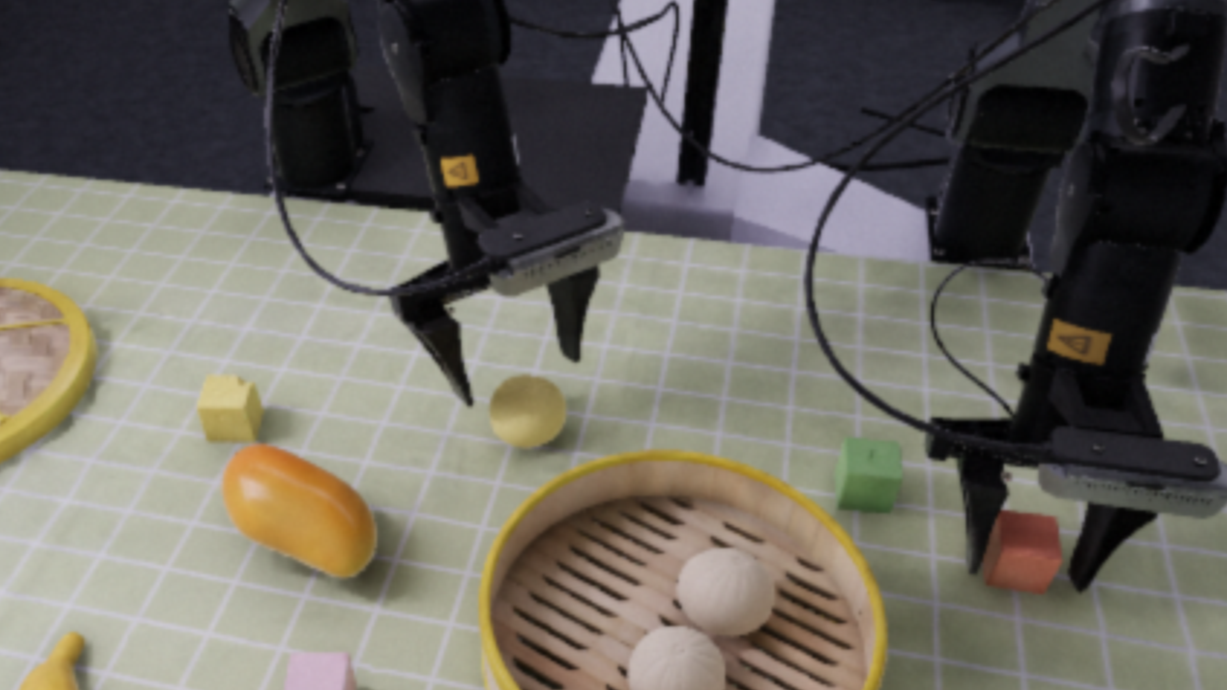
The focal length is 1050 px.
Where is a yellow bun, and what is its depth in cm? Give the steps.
Location: (526, 424)
Endpoints: (490, 410), (565, 410)
Size in pixels = 565 - 490 = 75 px
Physical size ≈ 5.2 cm
Distance from the camera = focal length × physical size / size in pixels = 1050 × 5.2 / 75 = 72.8 cm
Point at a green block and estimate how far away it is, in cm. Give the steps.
Location: (877, 482)
Endpoints: (868, 440), (868, 513)
Size in pixels = 513 - 440 = 73 px
Physical size ≈ 4.7 cm
Distance from the camera = focal length × physical size / size in pixels = 1050 × 4.7 / 73 = 67.6 cm
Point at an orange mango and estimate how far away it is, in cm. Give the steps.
Location: (314, 511)
Endpoints: (223, 472), (373, 547)
Size in pixels = √((373 - 223)² + (547 - 472)²) = 168 px
Physical size ≈ 10.9 cm
Distance from the camera = focal length × physical size / size in pixels = 1050 × 10.9 / 168 = 68.1 cm
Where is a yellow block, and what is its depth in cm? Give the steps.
Location: (236, 413)
Endpoints: (230, 374), (230, 443)
Size in pixels = 443 - 374 = 69 px
Physical size ≈ 4.9 cm
Distance from the camera = focal length × physical size / size in pixels = 1050 × 4.9 / 69 = 74.6 cm
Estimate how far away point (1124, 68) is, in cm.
46.8
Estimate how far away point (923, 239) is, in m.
0.911
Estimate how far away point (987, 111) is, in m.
0.784
